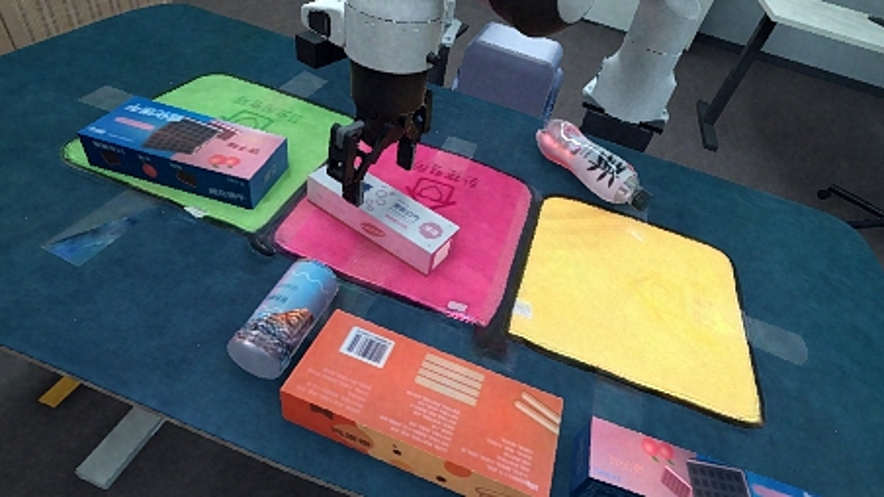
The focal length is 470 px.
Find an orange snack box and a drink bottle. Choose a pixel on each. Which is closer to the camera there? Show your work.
Orange snack box: at (441, 419), depth ≈ 38.6 cm
Drink bottle: at (595, 165), depth ≈ 72.5 cm
Compare the depths: 38.6 < 72.5
Answer: orange snack box
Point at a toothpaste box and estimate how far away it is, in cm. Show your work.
Location: (396, 222)
Edge pixels: (314, 172), (448, 256)
Apparent span = √((448 - 314)² + (256 - 172)²) = 158 px
Real span ≈ 19.6 cm
Distance from the camera = focal length × real span / apparent span = 470 × 19.6 / 158 = 58.3 cm
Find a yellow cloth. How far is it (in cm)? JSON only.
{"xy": [609, 317], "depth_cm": 56.5}
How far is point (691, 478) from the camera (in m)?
0.396
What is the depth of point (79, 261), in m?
0.487
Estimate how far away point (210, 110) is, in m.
0.716
